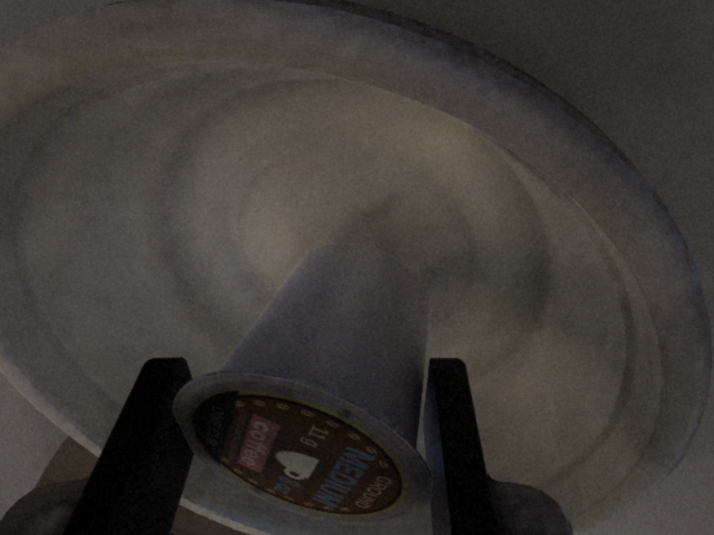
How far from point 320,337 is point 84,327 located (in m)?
0.08

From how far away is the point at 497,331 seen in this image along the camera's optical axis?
5.95 inches

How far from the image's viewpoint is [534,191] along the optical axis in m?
0.11

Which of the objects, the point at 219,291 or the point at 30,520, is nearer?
the point at 30,520

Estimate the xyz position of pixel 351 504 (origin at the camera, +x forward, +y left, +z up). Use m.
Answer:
(0.100, 0.001, -0.048)

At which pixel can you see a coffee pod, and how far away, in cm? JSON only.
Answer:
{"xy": [309, 363], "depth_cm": 8.5}

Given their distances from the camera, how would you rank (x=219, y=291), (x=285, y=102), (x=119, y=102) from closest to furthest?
(x=119, y=102), (x=285, y=102), (x=219, y=291)

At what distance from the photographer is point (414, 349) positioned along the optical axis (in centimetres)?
10.2

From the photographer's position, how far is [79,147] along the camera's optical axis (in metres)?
0.10

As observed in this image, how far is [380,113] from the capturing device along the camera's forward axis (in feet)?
0.39

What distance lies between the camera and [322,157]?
0.438 feet

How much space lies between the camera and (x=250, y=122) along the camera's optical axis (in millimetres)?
126

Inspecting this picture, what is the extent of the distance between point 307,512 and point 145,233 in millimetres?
87

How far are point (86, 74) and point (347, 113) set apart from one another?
0.06 m

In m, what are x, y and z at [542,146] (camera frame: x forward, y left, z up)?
(0.062, -0.023, 0.015)

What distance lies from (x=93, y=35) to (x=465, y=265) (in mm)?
107

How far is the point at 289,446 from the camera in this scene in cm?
9.1

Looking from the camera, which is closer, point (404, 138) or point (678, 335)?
point (678, 335)
